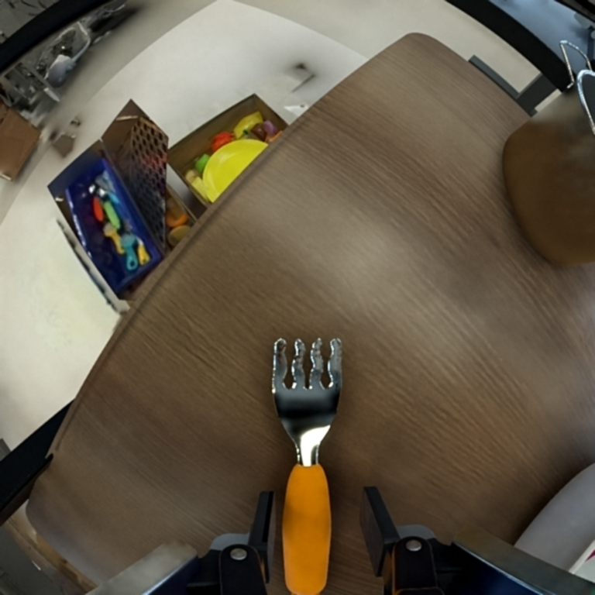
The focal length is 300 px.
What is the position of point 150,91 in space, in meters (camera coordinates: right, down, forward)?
(-0.549, -0.769, 0.823)

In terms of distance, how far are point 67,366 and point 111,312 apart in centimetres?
28.5

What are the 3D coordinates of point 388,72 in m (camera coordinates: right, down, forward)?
(0.050, -0.124, 0.124)

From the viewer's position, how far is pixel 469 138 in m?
0.12

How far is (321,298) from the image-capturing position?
0.389ft

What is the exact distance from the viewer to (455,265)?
0.12 metres

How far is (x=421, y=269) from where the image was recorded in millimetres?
120

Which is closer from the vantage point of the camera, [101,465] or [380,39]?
[101,465]

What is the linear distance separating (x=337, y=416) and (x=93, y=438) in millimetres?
123

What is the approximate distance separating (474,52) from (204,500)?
5.576 feet

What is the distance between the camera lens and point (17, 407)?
76.2 centimetres

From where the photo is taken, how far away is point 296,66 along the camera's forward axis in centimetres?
83.6

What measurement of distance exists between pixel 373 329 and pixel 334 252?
36mm

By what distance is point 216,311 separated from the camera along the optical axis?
11.8 cm

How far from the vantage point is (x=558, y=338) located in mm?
120

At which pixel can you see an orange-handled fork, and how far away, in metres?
(314,506), 0.096 metres
